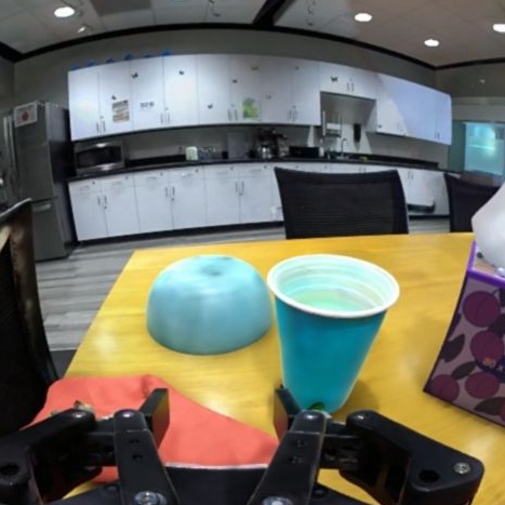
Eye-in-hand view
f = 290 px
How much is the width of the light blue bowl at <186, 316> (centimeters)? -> about 15.3 cm
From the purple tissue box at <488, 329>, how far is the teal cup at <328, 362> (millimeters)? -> about 140 mm
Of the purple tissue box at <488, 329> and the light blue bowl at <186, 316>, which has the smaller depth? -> the purple tissue box
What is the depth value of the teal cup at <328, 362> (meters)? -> about 0.183 m
